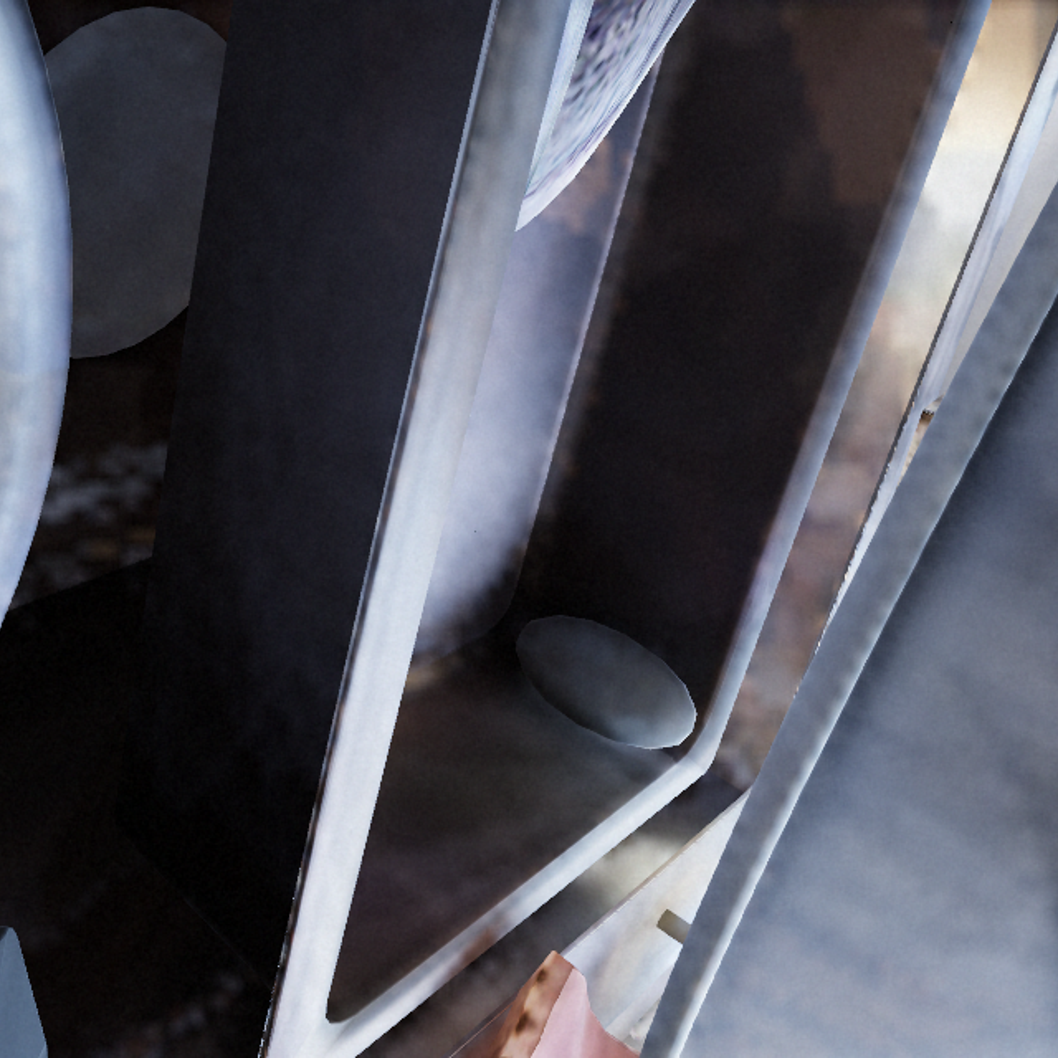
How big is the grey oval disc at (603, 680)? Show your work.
True span ~ 6.9 cm
Edges: (524, 628), (687, 736)
Span in pixels = sqrt((687 - 524)**2 + (736 - 628)**2) = 196 px
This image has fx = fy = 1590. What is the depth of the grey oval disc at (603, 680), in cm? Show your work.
Distance = focal length * true span / span in pixels = 1590 * 6.9 / 196 = 56.0 cm
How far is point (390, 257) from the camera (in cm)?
31.7
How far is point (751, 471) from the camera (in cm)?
51.5
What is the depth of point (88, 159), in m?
0.477
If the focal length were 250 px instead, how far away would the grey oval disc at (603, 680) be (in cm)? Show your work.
Distance = focal length * true span / span in pixels = 250 * 6.9 / 196 = 8.8 cm
